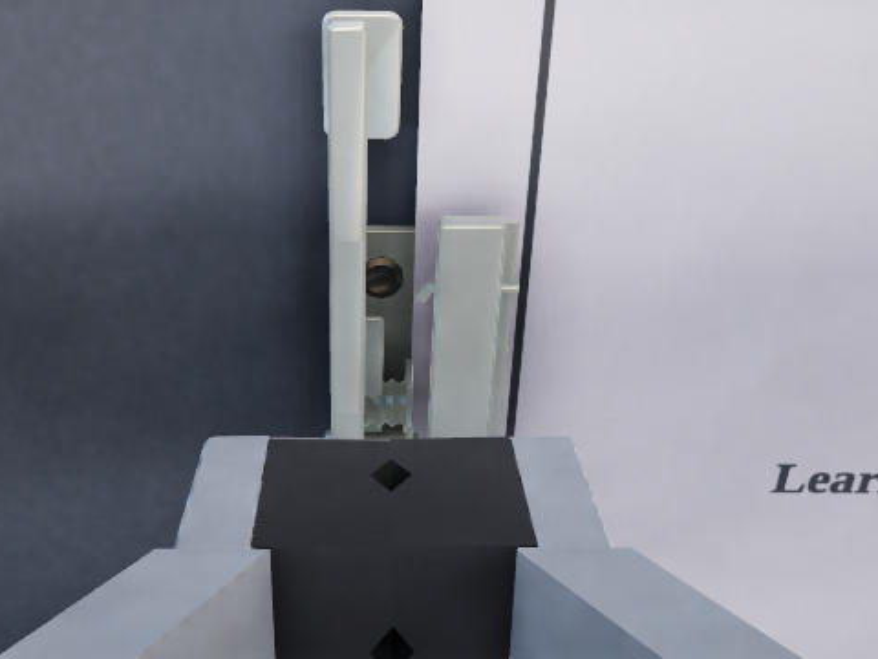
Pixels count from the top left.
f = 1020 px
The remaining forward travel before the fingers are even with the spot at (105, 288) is 0.08 m.
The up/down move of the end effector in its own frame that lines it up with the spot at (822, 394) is 0.03 m down.
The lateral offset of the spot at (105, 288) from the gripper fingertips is 0.04 m left.
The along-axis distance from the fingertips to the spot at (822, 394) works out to 0.08 m.
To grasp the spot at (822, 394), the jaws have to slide right.
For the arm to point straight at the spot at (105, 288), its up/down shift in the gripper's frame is 0.01 m down.
